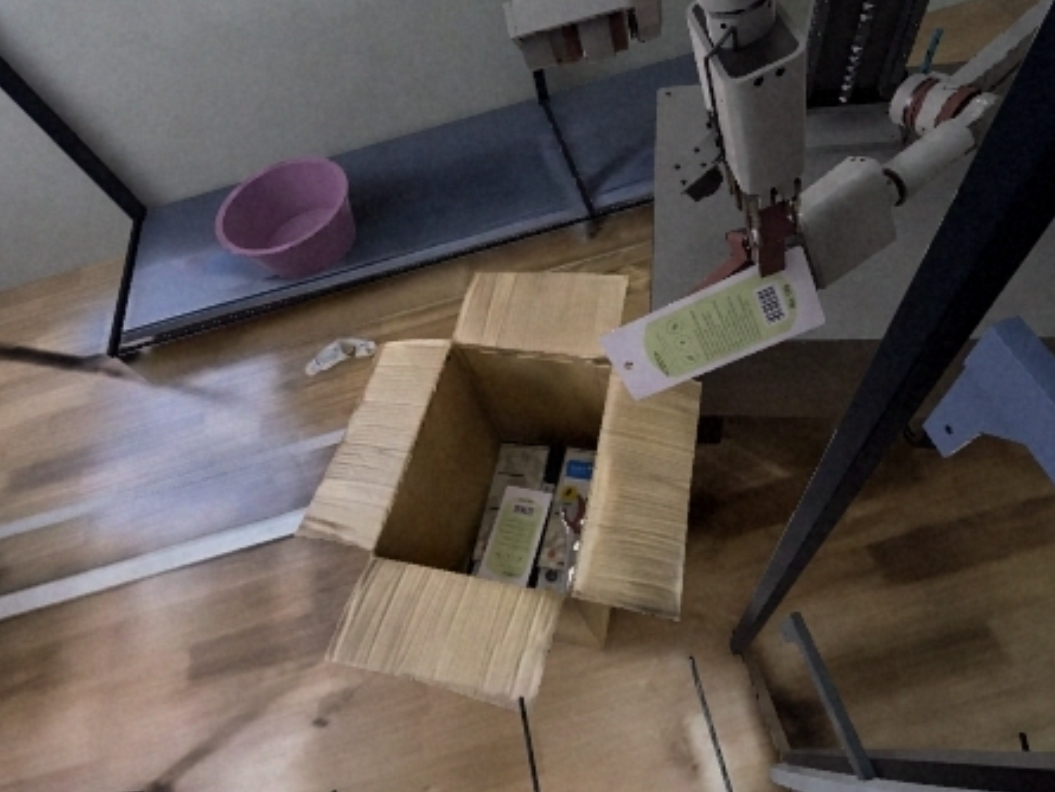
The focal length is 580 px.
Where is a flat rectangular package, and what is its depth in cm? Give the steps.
Pixel: (717, 326)
Opposite edges: (619, 372), (813, 283)
Size in pixels = √((813 − 619)² + (372 − 283)²) = 213 px
Actual size ≈ 18.3 cm
Distance from the camera = focal length × actual size / size in pixels = 580 × 18.3 / 213 = 49.8 cm
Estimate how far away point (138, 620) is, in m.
1.119
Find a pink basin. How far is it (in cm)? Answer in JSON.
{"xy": [283, 209], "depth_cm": 145.3}
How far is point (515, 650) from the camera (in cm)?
58.6
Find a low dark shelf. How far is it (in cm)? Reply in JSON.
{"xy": [518, 155], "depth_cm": 148.2}
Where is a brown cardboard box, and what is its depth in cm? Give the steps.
Pixel: (392, 501)
Opposite edges: (327, 470), (687, 504)
Size in pixels = √((687 − 327)² + (504 − 470)²) = 362 px
Actual size ≈ 45.9 cm
Distance from the camera = focal length × actual size / size in pixels = 580 × 45.9 / 362 = 73.5 cm
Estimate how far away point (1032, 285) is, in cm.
72.5
